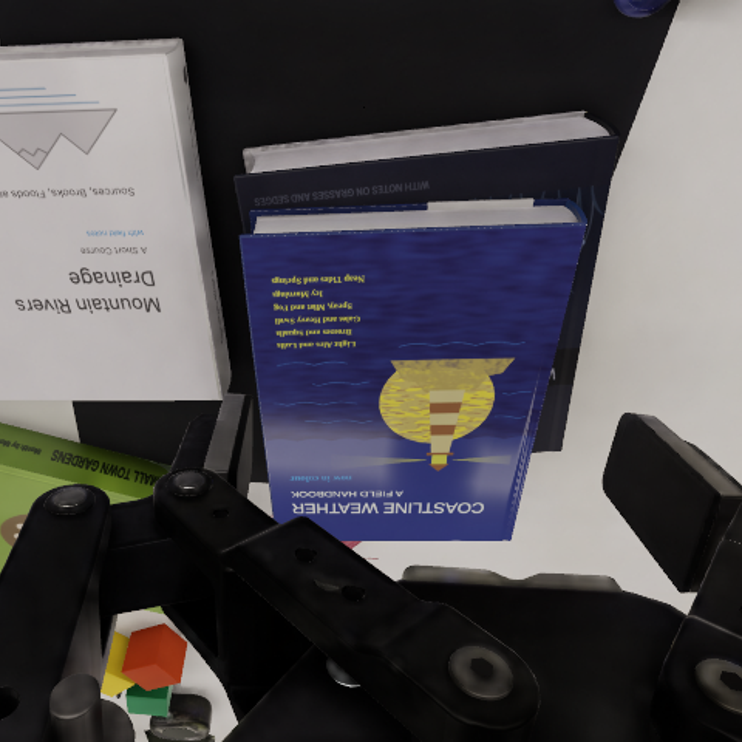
(1) aim check on the dark book at pixel 323,169, tolerance 30 millimeters
(yes/no)
Solution: No.
(2) aim check on the blue book at pixel 384,339, tolerance 40 millimeters
(yes/no)
Solution: No.
(3) Is it a move to the right to line the TCP up with the white book at pixel 51,305? (yes/no)
Solution: No.
(4) gripper pushed 100 millimeters where it points... still short of the blue book at pixel 384,339? (yes/no)
Solution: Yes.
(5) To get my fingers lined up with the spot at pixel 138,428, which way and how far do I move sideways, in mm?
Solution: Left by 176 millimeters.
